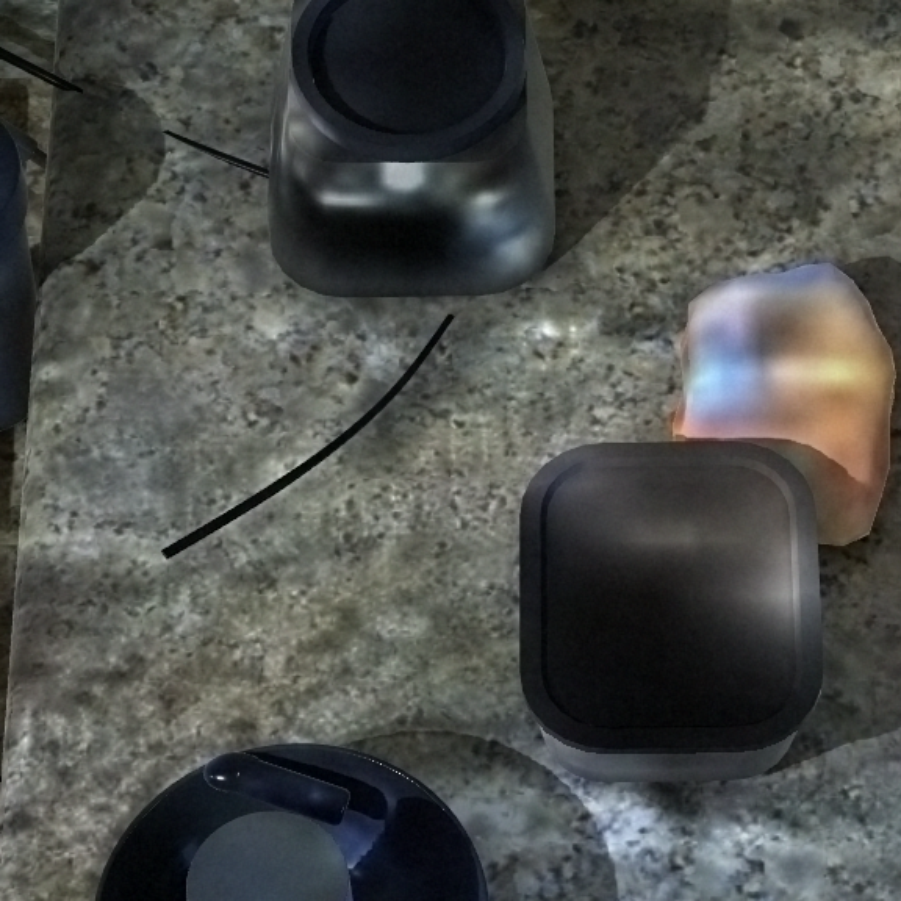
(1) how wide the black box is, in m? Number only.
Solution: 0.15
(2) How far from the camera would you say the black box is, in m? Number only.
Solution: 1.98
